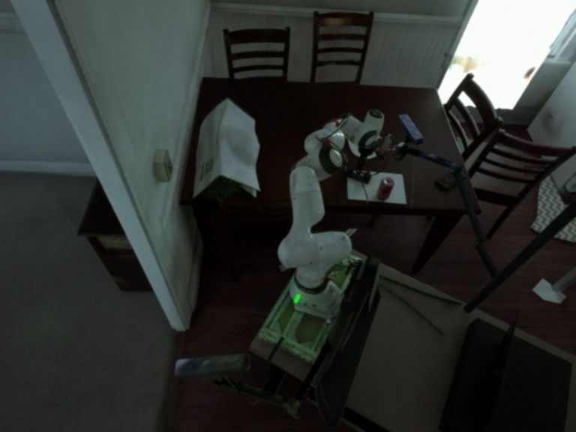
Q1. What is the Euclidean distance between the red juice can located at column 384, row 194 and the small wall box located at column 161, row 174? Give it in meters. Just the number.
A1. 1.05

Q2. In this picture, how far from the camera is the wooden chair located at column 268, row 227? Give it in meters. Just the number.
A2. 2.05

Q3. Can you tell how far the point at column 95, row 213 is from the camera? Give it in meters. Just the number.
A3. 1.99

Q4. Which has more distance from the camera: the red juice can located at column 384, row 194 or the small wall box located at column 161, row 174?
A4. red juice can

